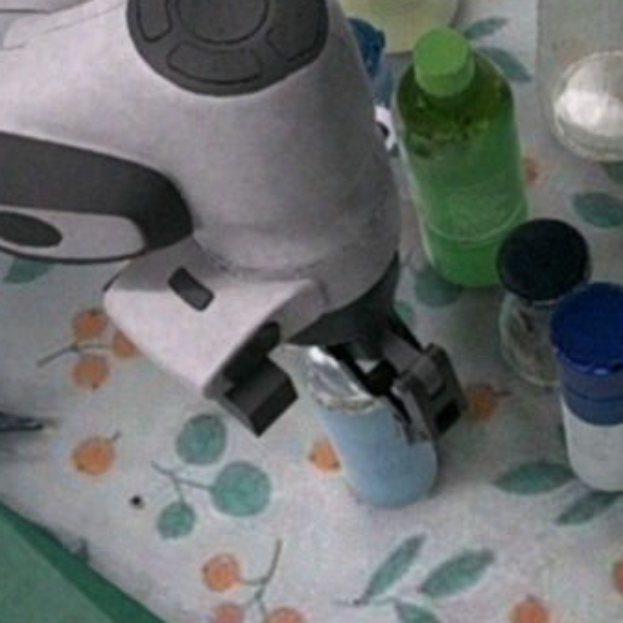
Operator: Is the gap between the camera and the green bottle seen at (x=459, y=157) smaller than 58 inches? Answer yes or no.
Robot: yes
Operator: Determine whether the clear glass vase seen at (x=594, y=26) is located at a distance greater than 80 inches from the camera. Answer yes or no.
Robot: no
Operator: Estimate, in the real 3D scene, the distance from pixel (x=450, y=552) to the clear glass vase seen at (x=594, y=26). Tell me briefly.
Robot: 11.5 inches
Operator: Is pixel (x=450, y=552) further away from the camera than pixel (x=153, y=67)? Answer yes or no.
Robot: yes
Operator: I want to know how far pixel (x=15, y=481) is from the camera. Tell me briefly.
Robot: Maybe 49.0 inches.
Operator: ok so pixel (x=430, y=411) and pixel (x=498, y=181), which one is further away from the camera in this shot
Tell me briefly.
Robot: That's pixel (x=498, y=181).
